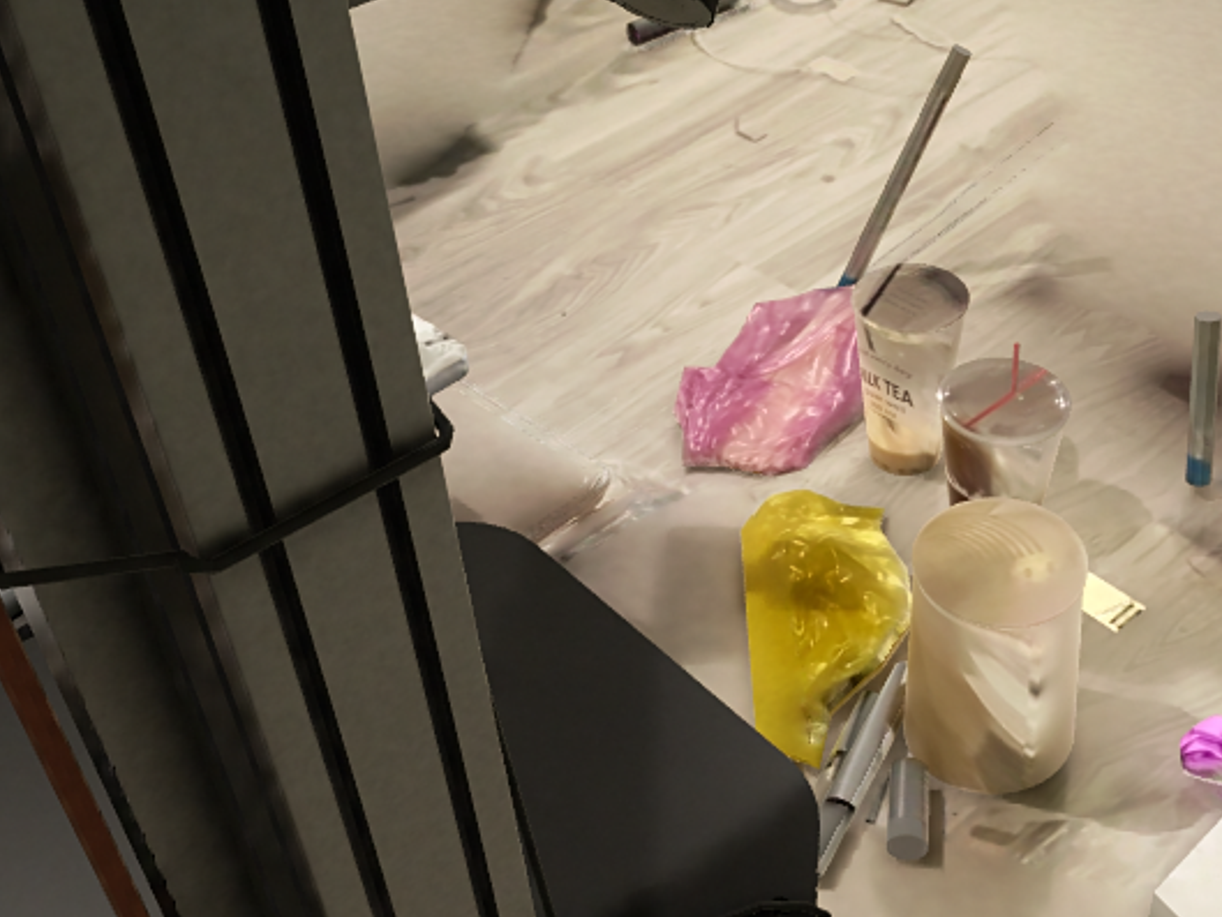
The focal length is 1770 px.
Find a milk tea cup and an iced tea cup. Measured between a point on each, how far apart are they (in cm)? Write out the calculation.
Milk tea cup: at (892, 324), depth: about 152.2 cm
Iced tea cup: at (980, 405), depth: about 150.9 cm
Difference in the image plane: about 10.2 cm
Depth difference = 152.2 - 150.9 = 1.3 cm
Straight-line distance = sqrt(difference in the image plane^2 + depth difference^2) = sqrt(10.2^2 + 1.3^2) = 10.3 cm
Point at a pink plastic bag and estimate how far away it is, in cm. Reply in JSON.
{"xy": [798, 361], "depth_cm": 172.8}
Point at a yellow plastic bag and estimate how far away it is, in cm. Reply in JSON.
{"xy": [818, 617], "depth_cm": 146.6}
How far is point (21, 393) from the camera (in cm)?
52.5
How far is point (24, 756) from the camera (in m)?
0.999
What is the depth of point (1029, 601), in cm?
126.5
